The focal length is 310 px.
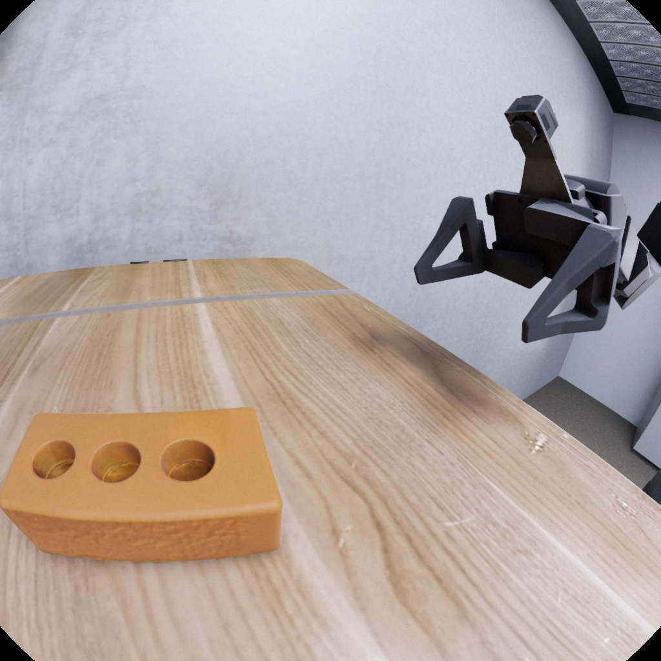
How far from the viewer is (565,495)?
13.0cm

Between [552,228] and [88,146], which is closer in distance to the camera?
[552,228]

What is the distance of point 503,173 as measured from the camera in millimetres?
830

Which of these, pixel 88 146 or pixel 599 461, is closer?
pixel 599 461

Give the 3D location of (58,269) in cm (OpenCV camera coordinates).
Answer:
(-48.5, -10.9, 38.5)

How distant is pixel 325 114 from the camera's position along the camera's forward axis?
0.512 m

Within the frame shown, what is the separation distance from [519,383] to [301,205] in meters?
1.700

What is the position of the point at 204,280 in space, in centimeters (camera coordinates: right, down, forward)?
(-17.9, -7.1, 40.5)

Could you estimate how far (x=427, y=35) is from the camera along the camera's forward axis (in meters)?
0.506

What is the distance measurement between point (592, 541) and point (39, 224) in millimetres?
757

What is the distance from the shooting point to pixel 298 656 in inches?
2.38

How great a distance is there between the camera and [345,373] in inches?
9.32

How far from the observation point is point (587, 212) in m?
0.134

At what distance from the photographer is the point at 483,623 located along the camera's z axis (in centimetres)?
7.0

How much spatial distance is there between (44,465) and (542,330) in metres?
0.241

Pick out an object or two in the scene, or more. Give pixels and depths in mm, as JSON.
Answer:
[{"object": "orange brick block", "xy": [134, 483], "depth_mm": 79}]

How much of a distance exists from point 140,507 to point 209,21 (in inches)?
26.99

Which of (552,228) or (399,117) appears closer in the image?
(552,228)
